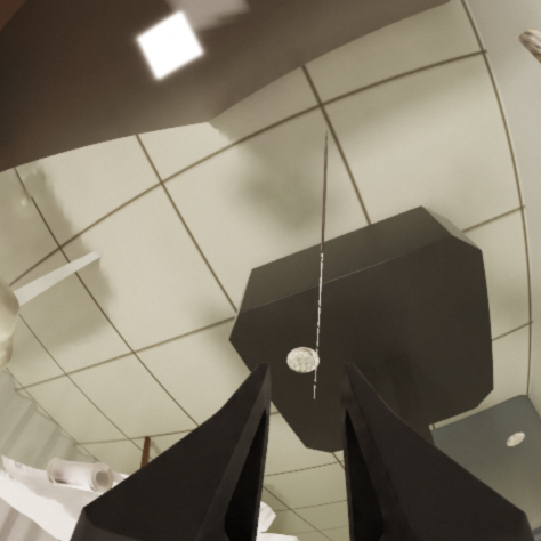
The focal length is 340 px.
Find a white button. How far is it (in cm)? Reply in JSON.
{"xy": [304, 361], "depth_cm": 11.7}
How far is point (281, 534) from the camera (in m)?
0.204
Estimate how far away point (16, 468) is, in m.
0.195
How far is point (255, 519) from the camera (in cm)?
7.6
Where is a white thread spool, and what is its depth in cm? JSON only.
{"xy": [72, 473], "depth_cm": 15.6}
